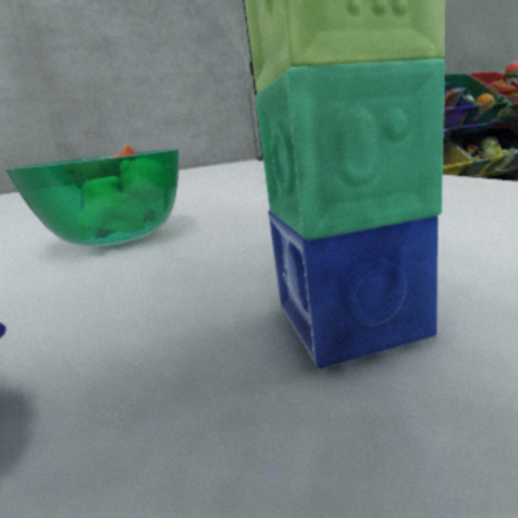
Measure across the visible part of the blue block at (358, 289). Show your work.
Real span ≈ 7.4 cm
Opposite edges: (278, 289), (437, 289)
Span in pixels = 437 − 278 = 159 px
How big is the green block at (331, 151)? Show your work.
Real span ≈ 7.2 cm
Opposite edges: (263, 155), (443, 145)
Span in pixels = √((443 − 263)² + (155 − 145)²) = 180 px
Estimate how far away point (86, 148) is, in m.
1.020
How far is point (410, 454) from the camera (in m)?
0.092
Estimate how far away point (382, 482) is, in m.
0.086
